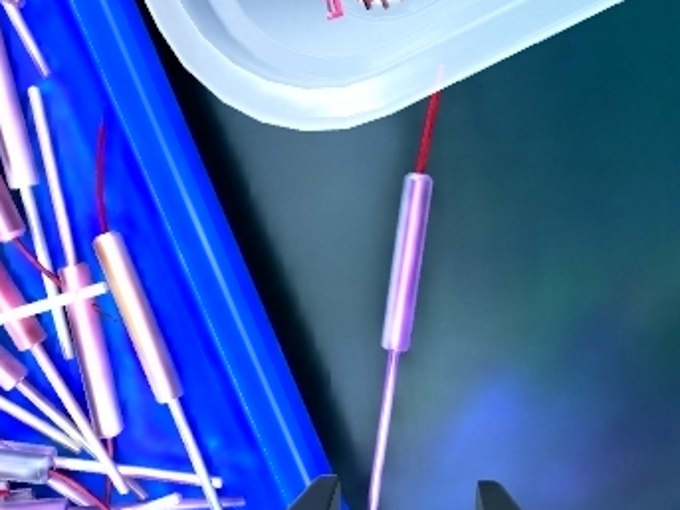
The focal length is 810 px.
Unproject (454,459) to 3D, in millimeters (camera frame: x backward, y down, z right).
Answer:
(-174, 44, 25)

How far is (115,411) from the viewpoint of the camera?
17.0cm

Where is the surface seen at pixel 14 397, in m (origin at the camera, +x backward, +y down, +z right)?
(-0.176, 0.031, -0.070)

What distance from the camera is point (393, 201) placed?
0.167 meters

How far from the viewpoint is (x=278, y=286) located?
0.563 feet

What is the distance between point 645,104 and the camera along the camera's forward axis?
0.525 ft

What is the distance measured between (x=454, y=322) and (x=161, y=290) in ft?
0.202

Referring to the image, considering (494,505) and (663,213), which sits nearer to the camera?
(494,505)

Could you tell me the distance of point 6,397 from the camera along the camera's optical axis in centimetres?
17.6

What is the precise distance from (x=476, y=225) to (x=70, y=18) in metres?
0.092

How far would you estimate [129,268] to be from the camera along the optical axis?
0.165 meters

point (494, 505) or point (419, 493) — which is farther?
point (419, 493)

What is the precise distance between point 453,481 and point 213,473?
0.052 m

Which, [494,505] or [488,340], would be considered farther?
[488,340]

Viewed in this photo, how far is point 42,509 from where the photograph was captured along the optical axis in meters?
0.166

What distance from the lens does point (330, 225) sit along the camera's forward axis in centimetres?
16.9

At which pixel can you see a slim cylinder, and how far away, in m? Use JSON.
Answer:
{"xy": [407, 213], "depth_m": 0.161}

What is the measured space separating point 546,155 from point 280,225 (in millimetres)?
57
